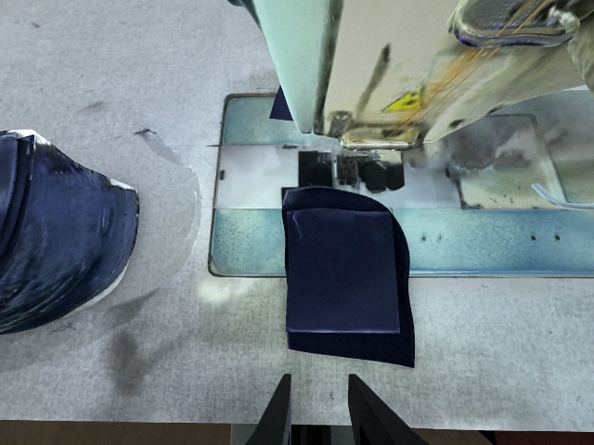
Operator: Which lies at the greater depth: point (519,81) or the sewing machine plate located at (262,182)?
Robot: The sewing machine plate located at (262,182) is more distant.
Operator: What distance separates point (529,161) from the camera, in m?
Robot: Around 0.187 meters.
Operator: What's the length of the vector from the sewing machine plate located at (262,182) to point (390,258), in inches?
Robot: The distance is about 5.1 inches.
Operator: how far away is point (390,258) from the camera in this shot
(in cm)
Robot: 15.9 centimeters or so.
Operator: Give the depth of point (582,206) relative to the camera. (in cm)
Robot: Roughly 7.7 centimeters.
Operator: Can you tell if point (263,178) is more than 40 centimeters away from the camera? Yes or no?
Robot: no
